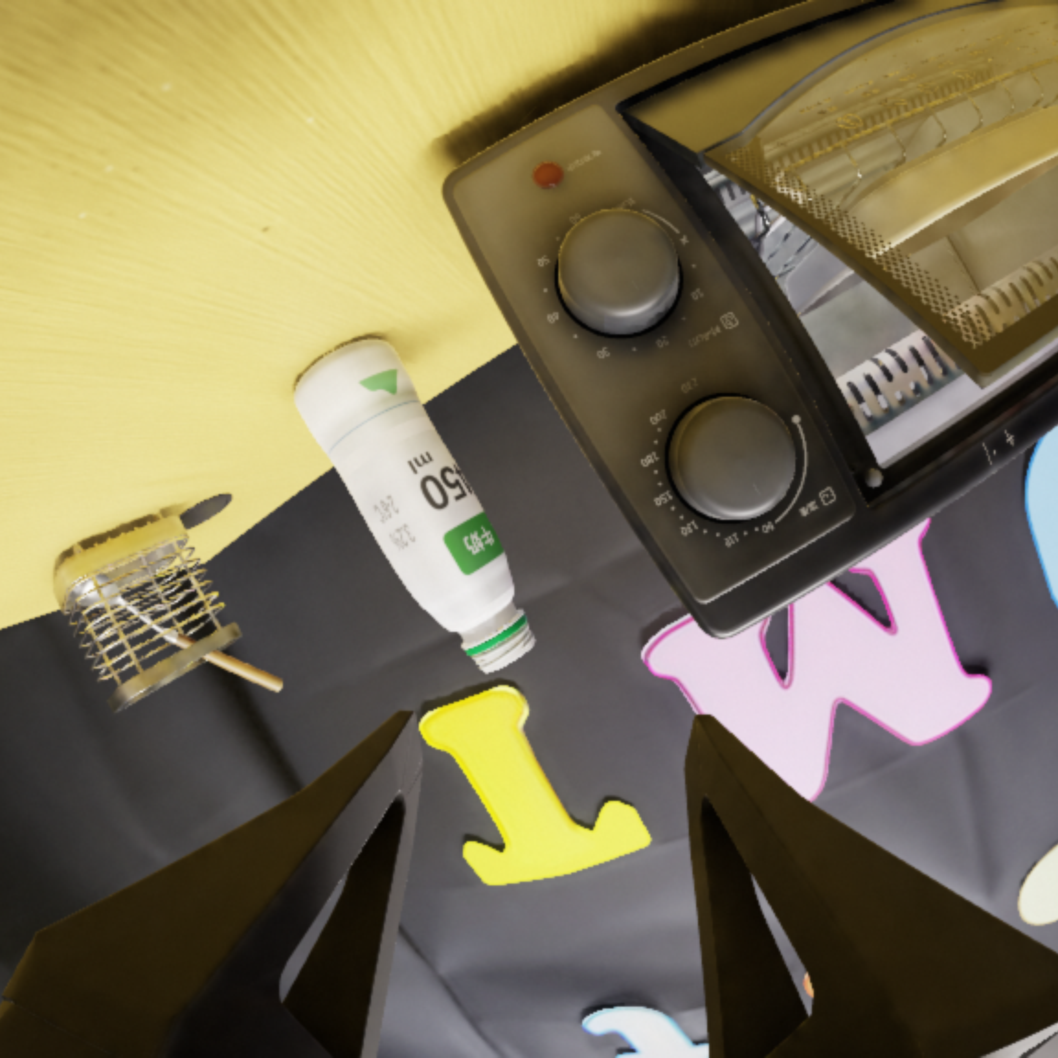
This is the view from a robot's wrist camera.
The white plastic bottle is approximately 0.059 m in width.
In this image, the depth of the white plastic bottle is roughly 0.312 m.
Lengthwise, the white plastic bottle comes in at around 0.193 m.
